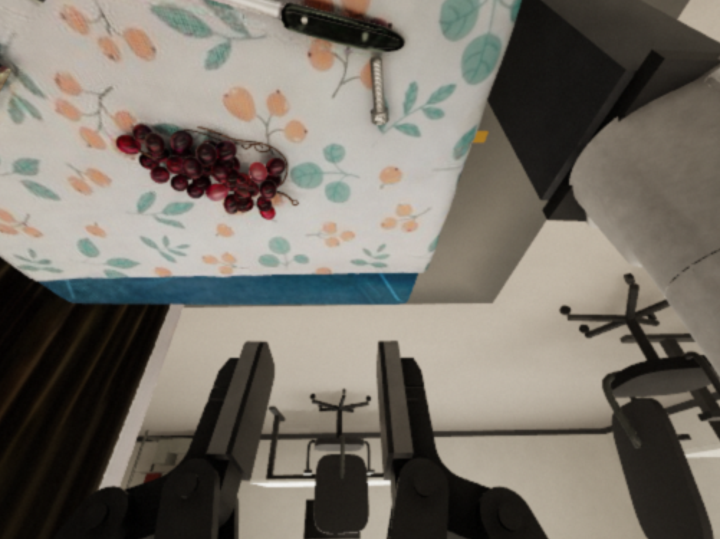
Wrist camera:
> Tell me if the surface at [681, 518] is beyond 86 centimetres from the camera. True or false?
true
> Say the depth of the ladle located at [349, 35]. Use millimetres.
Somewhere near 227 millimetres.
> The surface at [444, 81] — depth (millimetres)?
That's 263 millimetres.
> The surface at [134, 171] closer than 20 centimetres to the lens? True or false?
false
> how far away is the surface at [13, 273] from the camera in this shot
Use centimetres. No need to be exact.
It's roughly 64 centimetres from the lens.
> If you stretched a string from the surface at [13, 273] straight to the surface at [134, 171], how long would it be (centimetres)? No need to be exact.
~58 centimetres
